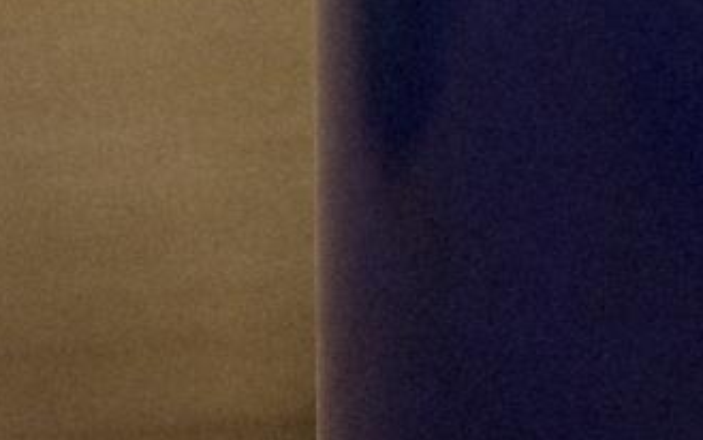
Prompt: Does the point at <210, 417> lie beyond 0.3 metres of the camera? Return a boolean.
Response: True

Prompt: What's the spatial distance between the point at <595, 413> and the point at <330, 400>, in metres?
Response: 0.040 metres

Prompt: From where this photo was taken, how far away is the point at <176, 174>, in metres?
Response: 0.610 metres

